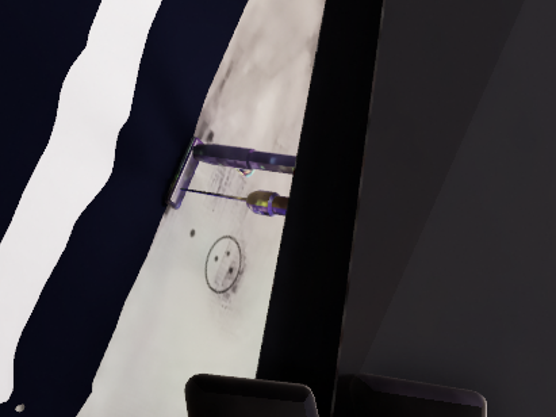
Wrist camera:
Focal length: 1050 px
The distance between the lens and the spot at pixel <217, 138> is 41.5cm.
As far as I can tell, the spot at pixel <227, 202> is 42.6cm from the camera.
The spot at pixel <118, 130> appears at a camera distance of 36.6cm.
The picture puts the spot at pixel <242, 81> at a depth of 42.3cm.
